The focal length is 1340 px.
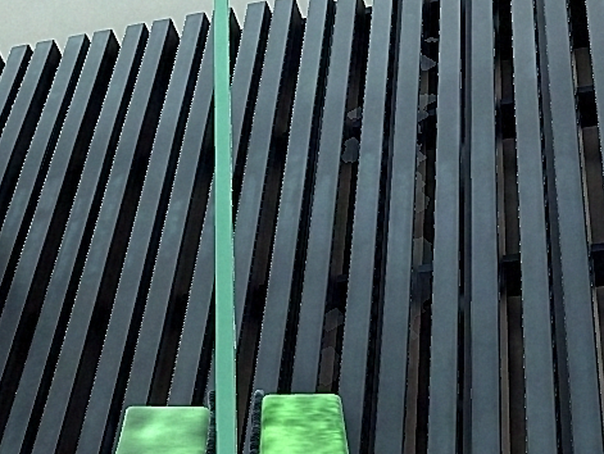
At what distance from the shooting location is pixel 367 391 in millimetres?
229

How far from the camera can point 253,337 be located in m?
0.252

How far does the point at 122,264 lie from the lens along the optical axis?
27.7 centimetres

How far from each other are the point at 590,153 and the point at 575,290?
6.9 centimetres

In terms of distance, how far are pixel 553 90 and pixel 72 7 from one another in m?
0.179

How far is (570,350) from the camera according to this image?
22.1 centimetres

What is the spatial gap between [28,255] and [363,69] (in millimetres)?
98

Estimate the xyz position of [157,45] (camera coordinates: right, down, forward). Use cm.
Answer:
(-3.5, -4.3, 31.8)

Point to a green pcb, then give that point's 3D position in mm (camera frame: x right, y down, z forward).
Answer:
(226, 293), at (-7, 6, 118)

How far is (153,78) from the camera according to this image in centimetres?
30.9

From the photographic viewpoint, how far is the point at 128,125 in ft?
0.980

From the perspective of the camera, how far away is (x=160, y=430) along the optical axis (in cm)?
11.4

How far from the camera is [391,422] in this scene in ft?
0.726

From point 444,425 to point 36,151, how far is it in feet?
0.418

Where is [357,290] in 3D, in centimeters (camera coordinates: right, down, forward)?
(1.0, 1.1, 24.4)
